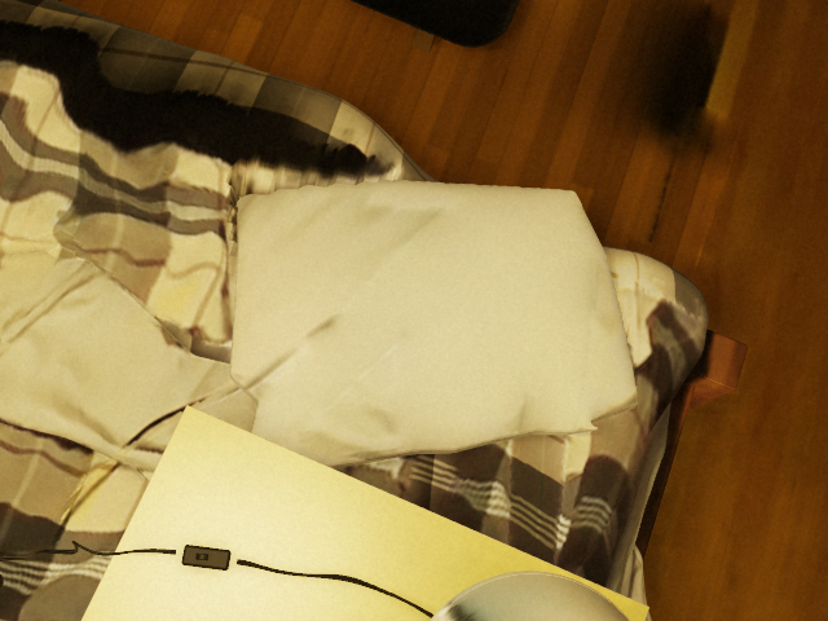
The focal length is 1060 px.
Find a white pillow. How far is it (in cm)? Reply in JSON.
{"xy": [444, 299], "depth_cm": 151.7}
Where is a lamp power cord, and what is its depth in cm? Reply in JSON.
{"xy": [192, 559], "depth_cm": 109.5}
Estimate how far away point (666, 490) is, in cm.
229.4
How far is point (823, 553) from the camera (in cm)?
230.4
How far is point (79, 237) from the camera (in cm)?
155.5
